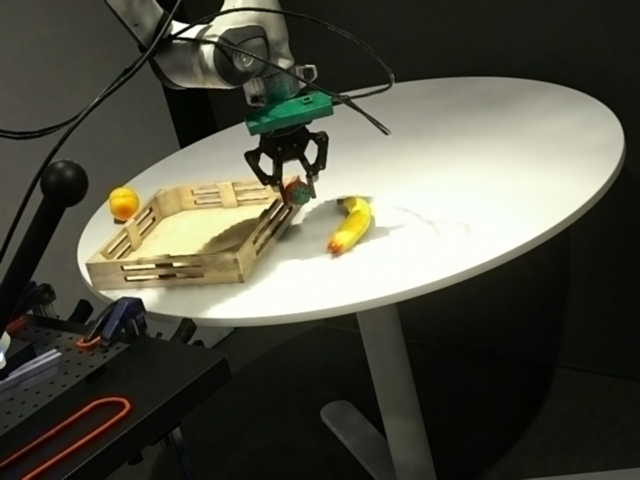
Of the round yellow-orange fruit located at (127, 202) and the spot at pixel (189, 391), the one farther from the camera is the round yellow-orange fruit located at (127, 202).
By my estimate, the red strawberry located at (293, 195) is 2.23 meters from the camera.
In camera coordinates, the wooden crate located at (233, 236) has a depth of 2.38 meters.
From the lens, the yellow banana located at (352, 222) is about 2.24 meters away.
The spot at pixel (137, 263) has a depth from the camera of 2.26 meters.
Measured in 3D, the distance from the yellow banana located at (352, 222) to the red strawberry located at (293, 195) is 0.11 meters.
The spot at pixel (189, 391) and the wooden crate located at (233, 236) are 0.63 meters apart.
The depth of the spot at pixel (46, 84) is 3.15 meters.
